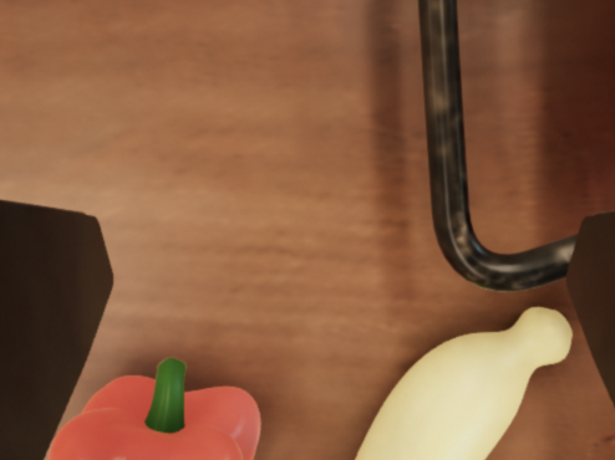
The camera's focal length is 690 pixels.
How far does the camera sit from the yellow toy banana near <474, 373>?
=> 6.6 inches or so.
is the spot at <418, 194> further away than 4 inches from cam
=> Yes.
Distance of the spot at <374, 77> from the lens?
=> It's about 7.2 inches away.
